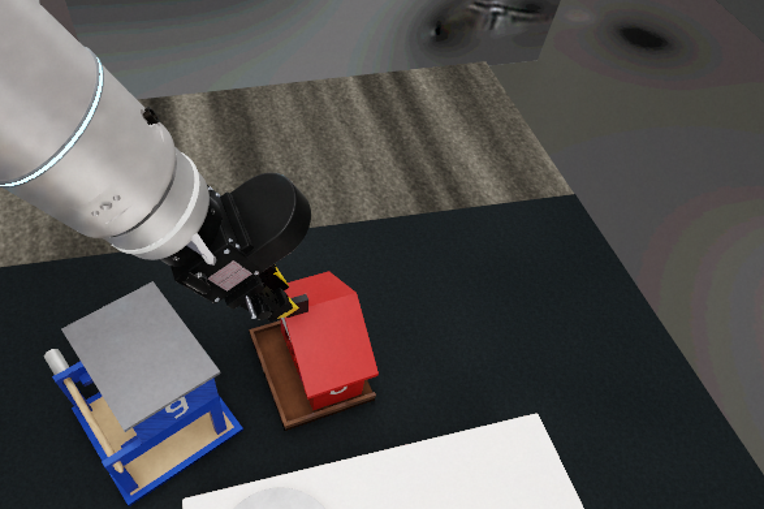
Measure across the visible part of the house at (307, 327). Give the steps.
Physical span: about 17.6 cm
Edge pixels: (291, 281), (337, 412)
Span in pixels = sqrt((337 - 291)^2 + (412 - 281)^2) = 139 px
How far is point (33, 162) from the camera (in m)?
0.322
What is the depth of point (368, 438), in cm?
72.3
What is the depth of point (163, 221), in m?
0.405
